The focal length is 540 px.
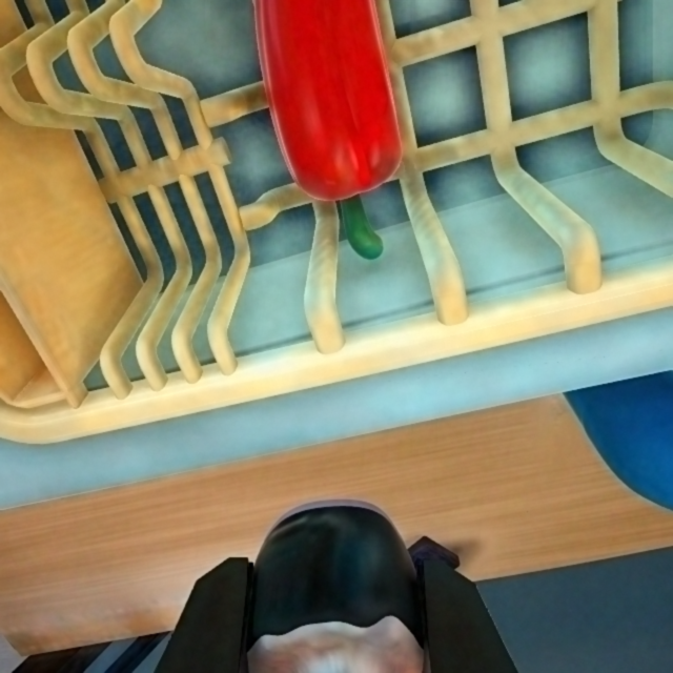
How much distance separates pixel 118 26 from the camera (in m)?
0.09

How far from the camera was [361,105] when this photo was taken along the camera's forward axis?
11.0 cm

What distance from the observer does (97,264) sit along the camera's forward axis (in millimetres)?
127

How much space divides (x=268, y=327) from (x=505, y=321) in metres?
0.06

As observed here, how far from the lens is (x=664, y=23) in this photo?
0.13m

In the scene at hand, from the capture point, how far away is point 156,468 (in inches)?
5.23

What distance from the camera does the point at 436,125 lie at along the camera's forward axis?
0.14 meters

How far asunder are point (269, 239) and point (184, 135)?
3.6cm

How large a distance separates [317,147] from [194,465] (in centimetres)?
8.0

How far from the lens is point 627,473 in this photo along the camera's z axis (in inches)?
5.67

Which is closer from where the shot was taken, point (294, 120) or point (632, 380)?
point (294, 120)

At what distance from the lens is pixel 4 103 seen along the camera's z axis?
98 millimetres

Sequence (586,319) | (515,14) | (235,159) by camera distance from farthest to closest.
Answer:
(235,159) > (515,14) > (586,319)

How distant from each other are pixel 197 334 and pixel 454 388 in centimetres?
6.5

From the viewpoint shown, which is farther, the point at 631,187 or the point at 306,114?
the point at 631,187

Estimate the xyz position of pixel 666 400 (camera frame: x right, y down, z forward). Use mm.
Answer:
(87, 17, 143)

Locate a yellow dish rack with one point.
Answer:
(57, 278)

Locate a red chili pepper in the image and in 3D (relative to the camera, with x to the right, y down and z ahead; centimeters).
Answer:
(327, 100), at (-0.2, -4.7, 10.8)

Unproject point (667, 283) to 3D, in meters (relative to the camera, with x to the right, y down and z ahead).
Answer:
(0.061, -0.010, 0.099)
